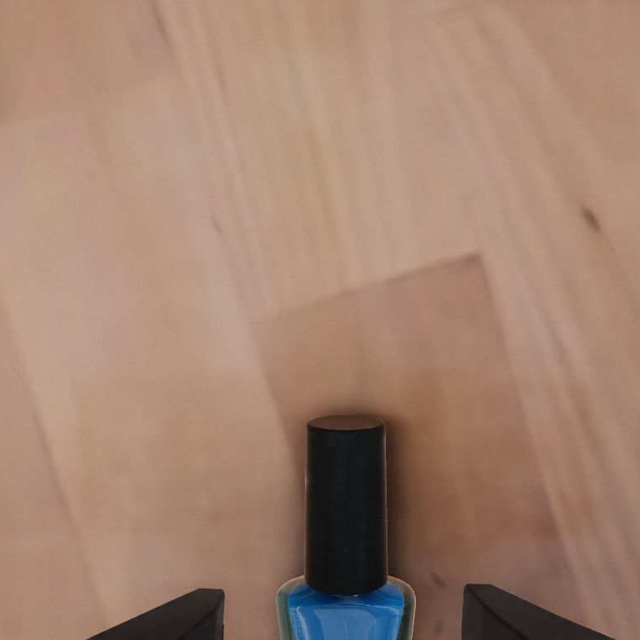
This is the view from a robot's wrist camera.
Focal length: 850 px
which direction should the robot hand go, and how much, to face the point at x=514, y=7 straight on Right: 34 millimetres; up: 94 millimetres.
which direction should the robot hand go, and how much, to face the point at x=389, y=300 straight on Right: 10 millimetres; up: 37 millimetres.
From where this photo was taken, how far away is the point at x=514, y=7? 167 millimetres.
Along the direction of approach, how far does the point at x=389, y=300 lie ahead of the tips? 49 millimetres.
